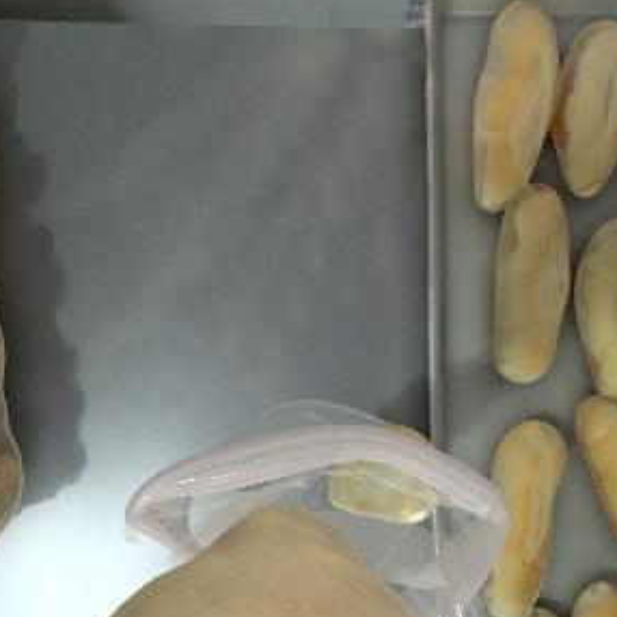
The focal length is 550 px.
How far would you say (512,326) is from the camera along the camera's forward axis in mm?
410

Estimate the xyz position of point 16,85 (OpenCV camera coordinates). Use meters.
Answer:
(-0.235, -0.174, 0.488)

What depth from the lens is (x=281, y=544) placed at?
8.4 cm

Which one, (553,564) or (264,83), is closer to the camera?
(553,564)

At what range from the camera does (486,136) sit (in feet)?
1.446

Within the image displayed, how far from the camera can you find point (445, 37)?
1.618ft

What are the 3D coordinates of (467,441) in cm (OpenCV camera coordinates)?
(13.0, 11.1, 43.5)

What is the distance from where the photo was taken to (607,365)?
0.417 meters

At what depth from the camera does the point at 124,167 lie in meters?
0.477

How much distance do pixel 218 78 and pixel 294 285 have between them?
18.1 cm

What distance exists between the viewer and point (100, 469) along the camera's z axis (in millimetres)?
434

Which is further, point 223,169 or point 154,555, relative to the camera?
point 223,169

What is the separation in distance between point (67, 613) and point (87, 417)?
0.516 feet

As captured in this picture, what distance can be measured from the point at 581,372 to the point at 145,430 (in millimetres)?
361

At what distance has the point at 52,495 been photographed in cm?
43.0

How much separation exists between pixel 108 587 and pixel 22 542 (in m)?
0.077

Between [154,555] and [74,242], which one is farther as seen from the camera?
[74,242]
